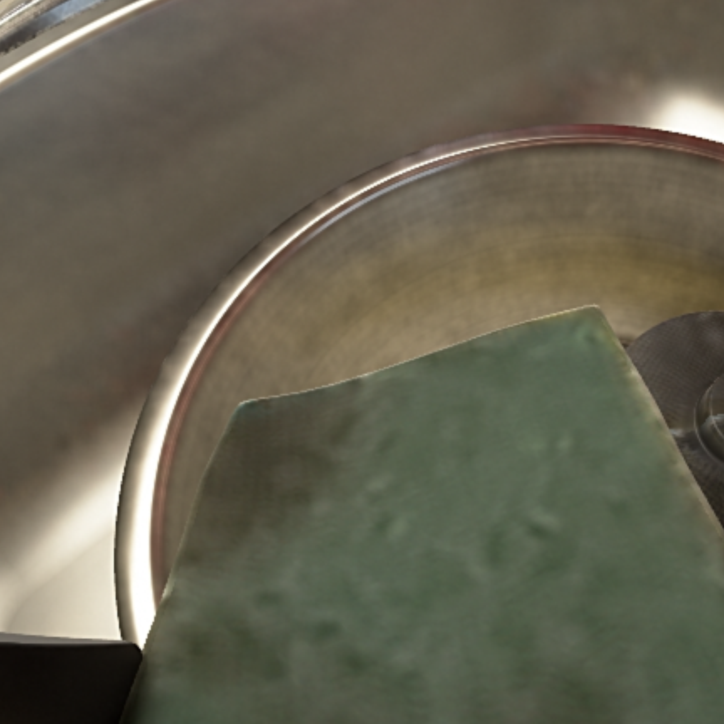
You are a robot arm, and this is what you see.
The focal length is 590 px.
[INFO] depth excess of the surface at (x=510, y=49) over the surface at (x=144, y=327) (m): 0.041
[INFO] the surface at (x=46, y=460) depth (from camera) (m): 0.226
[INFO] the surface at (x=563, y=518) or the surface at (x=463, y=260) in front: surface at (x=563, y=518)
[INFO] distance from the surface at (x=359, y=346) to the surface at (x=144, y=327) (m): 0.098
[INFO] the surface at (x=359, y=346) depth estimate (m): 0.202
[INFO] the surface at (x=423, y=181) to the surface at (x=563, y=518) dist (m): 0.138
[INFO] depth reading for the surface at (x=423, y=181) (m): 0.189
